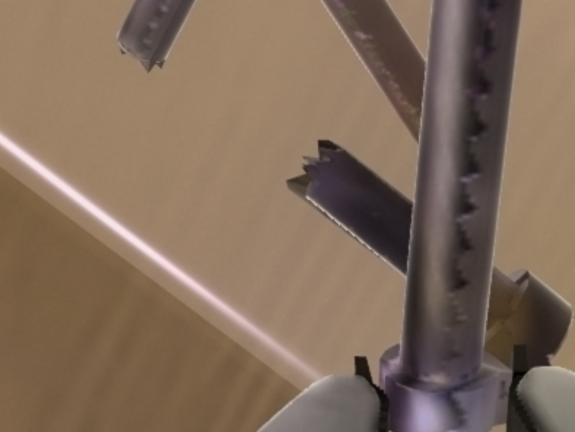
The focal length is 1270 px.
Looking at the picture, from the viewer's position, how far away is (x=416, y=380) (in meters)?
0.078

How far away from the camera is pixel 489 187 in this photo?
0.074 m

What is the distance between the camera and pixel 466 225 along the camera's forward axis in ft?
0.243

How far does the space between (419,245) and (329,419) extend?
0.013 m

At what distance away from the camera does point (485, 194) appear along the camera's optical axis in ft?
0.242

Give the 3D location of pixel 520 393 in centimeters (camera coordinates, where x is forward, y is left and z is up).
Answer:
(7.3, -1.3, -1.0)

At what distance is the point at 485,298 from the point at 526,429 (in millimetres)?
12

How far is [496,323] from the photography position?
0.136 meters

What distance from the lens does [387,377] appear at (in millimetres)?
78

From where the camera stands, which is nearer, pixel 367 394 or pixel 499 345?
pixel 367 394

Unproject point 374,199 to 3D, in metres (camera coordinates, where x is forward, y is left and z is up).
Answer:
(0.134, -0.009, 0.002)

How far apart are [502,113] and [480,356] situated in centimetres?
1.6

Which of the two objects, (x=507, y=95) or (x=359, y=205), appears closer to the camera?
(x=507, y=95)

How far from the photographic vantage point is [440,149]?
7.3cm

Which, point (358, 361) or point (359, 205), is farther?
point (359, 205)

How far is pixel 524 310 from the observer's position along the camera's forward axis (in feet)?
0.441
